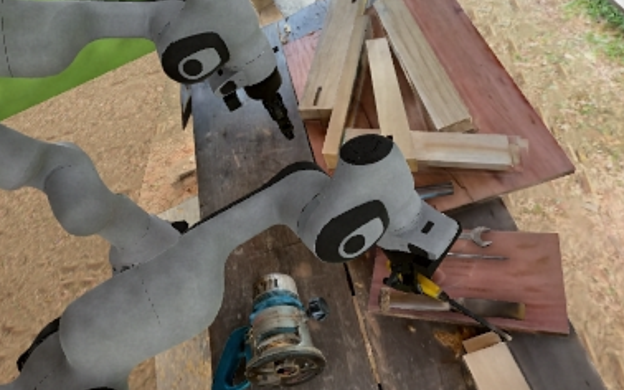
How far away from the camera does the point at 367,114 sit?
3.922 ft

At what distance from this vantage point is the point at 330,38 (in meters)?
1.32

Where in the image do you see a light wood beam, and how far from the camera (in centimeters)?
[428,154], 102.9 centimeters

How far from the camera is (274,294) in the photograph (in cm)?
90.7

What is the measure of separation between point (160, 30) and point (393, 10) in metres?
0.82

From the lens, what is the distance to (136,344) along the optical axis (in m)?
0.47

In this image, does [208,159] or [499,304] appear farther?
[208,159]

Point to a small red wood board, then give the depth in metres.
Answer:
(486, 280), 0.879 metres

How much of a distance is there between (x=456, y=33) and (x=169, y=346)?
1.12 metres

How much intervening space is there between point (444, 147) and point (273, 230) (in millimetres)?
452

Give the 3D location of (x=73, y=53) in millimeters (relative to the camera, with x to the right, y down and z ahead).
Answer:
(-366, -216, 654)

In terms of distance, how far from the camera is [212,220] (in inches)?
23.75

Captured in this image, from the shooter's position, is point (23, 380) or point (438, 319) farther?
point (438, 319)

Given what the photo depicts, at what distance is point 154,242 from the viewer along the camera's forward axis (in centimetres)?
105.6

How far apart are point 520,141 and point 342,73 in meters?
0.47

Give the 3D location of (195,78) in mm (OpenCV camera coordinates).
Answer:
(-193, -192, 722)

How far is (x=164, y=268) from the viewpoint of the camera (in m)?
0.50

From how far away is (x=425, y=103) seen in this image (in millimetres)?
1113
